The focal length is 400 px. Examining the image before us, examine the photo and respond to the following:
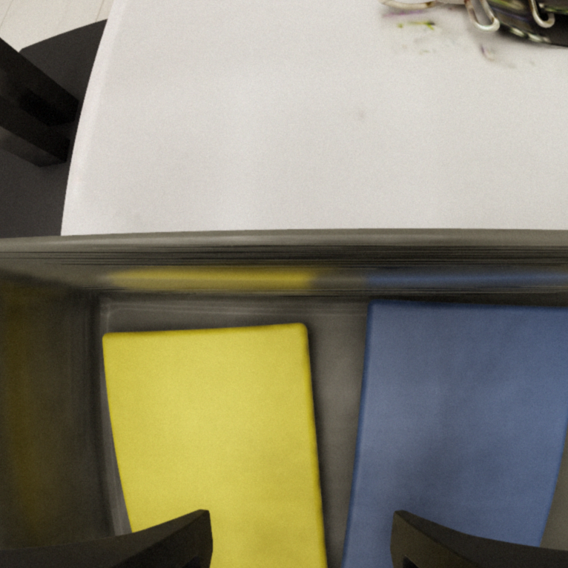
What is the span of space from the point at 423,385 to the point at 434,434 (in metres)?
0.016

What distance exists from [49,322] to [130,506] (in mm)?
70

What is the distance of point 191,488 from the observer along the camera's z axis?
0.115 m

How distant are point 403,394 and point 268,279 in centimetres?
5.5

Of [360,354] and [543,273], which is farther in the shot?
[360,354]

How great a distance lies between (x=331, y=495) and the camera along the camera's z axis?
0.114 meters

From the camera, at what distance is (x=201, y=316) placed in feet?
0.409

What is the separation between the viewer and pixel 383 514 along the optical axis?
4.14 inches

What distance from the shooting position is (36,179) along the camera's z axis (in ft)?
2.314

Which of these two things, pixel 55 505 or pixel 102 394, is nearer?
pixel 55 505

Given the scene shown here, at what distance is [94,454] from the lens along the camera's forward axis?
127 mm

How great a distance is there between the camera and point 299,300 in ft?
0.393

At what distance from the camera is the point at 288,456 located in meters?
0.111

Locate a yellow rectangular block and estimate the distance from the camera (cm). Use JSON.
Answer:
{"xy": [245, 468], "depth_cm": 11.3}

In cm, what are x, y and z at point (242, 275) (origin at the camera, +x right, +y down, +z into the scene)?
(-0.8, -0.2, 7.8)

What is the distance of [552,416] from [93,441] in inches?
6.16

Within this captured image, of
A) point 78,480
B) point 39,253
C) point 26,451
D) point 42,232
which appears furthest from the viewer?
point 42,232

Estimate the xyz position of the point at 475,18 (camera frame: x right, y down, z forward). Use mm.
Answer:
(71, -98, 110)
